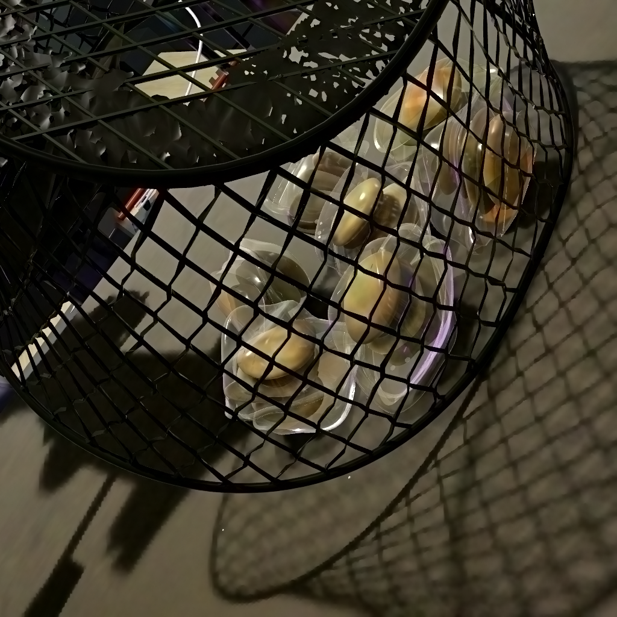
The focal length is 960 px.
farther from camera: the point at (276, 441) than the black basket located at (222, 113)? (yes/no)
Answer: yes
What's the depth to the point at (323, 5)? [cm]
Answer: ~19 cm
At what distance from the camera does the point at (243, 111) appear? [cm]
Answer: ~18 cm
